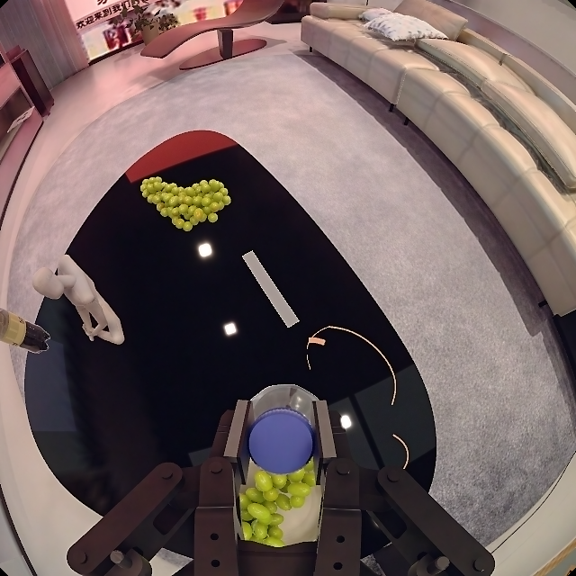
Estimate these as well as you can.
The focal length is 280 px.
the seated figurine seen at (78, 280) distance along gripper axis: 22.8 centimeters
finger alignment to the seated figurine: left by 31.6 centimeters, up by 0.3 centimeters
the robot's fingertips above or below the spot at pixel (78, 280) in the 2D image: below
